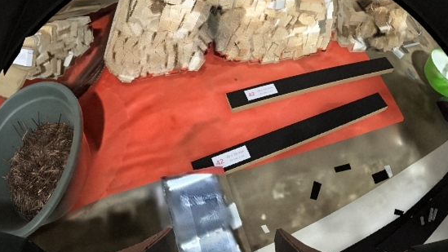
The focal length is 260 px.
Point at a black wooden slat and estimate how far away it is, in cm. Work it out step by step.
Location: (298, 137)
Opposite edges: (286, 126), (294, 147)
Span in the image = sqrt((294 - 286)**2 + (147 - 126)**2) = 22 px
Real span ~ 4.1 cm
Distance from the camera = focal length * real span / span in the image = 260 * 4.1 / 22 = 48.5 cm
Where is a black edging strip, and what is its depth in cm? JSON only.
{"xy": [410, 234], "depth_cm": 37.1}
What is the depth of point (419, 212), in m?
0.386
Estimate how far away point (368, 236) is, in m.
0.382
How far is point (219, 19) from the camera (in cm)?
46.7
